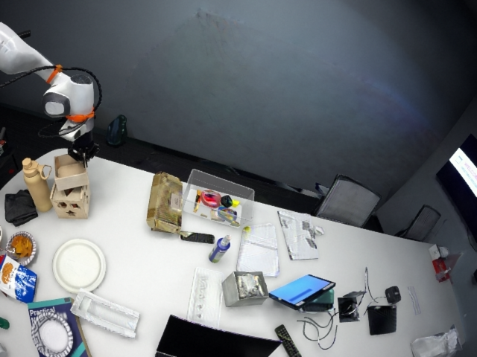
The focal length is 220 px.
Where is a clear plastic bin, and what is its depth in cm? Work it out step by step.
Position in the image: (205, 178)
Edge pixels: (184, 188), (253, 211)
Apparent span = sqrt((253 - 184)^2 + (211 - 188)^2) = 73 px
Physical span ≈ 32.8 cm
Depth = focal length * physical span / apparent span = 220 * 32.8 / 73 = 98.8 cm
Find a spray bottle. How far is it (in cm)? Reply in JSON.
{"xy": [215, 258], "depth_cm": 83.0}
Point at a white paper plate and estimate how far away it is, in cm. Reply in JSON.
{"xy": [76, 274], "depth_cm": 59.0}
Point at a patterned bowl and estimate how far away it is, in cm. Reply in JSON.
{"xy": [48, 329], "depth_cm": 38.1}
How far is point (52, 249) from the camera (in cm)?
60.1
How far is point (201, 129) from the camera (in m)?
2.086
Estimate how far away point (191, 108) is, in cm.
193.4
